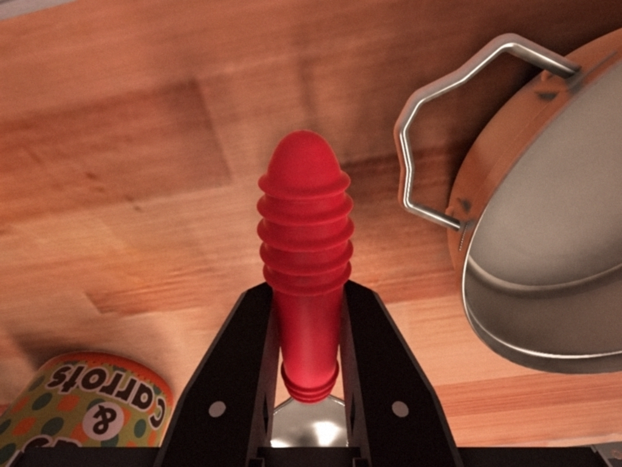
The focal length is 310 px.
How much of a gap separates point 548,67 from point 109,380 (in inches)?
7.22

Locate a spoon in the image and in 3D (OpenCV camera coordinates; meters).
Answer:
(304, 295), at (-0.002, 0.013, 0.068)

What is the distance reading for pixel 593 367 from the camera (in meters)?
0.107

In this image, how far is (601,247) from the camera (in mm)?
117

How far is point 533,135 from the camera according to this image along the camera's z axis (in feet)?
0.213

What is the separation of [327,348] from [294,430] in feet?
0.239

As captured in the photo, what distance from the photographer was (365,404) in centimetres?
5.3

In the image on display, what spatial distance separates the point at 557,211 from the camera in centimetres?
10.9

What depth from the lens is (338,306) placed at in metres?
0.076

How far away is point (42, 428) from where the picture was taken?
0.382ft

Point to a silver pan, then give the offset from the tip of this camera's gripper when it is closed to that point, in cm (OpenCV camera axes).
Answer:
[516, 280], offset (8.3, -0.3, 3.3)

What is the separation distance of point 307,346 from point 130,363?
0.114m

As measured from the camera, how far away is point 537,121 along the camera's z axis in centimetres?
6.6

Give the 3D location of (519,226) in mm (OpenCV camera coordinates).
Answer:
(75, -2, 112)

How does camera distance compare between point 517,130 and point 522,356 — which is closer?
point 517,130

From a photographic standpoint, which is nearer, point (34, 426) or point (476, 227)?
point (476, 227)

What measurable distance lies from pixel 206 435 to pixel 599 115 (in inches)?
5.06

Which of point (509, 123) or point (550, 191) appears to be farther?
point (550, 191)

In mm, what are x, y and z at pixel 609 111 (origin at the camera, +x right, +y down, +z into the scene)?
(87, -36, 92)
